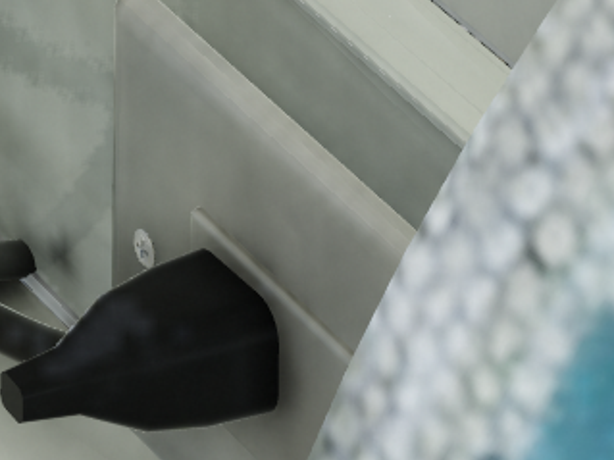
The difference in camera distance, the point at x=230, y=435 minus the point at x=439, y=360, is 0.23 metres.
distance from the point at x=255, y=185 to the point at x=474, y=355 is roughly 0.20 metres
Comparing the point at x=25, y=434 and the point at x=474, y=355, the smaller distance from the camera belongs to the point at x=474, y=355.
The point at x=79, y=22 is at a depth of 0.64 metres.
In the real scene, the point at x=25, y=434 and the point at x=79, y=22 are separated by 0.07 metres, point to point.
The distance between the lens and the point at x=576, y=412 is 0.38 metres.
